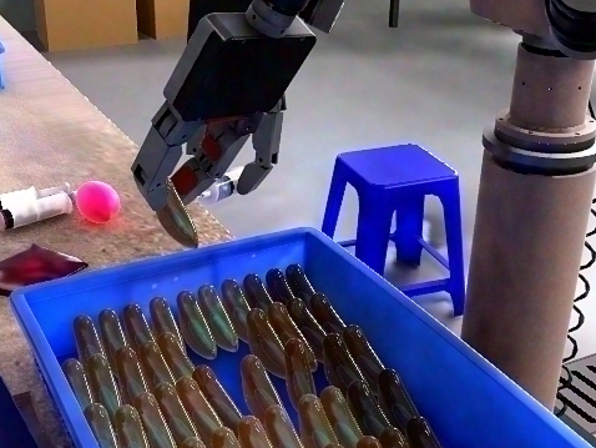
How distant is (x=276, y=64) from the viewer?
969mm

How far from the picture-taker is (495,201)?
1304 mm

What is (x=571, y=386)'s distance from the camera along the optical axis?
2272mm

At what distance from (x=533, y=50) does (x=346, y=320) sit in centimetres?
47.6

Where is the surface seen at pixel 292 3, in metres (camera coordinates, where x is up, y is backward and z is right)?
(0.216, -0.893, -0.006)

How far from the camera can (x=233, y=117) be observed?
1001 mm

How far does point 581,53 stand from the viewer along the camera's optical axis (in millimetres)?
915

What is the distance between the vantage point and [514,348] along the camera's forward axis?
1.372 metres

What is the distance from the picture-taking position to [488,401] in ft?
2.984

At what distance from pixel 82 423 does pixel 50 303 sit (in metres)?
0.265

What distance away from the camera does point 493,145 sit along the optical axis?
1.279 meters

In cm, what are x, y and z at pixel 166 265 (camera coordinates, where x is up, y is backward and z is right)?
(-5.1, -110.8, -16.3)

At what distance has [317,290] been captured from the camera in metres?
1.180

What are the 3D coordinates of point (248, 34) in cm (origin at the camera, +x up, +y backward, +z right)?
(18.9, -90.4, -5.0)

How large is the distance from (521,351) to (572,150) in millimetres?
314
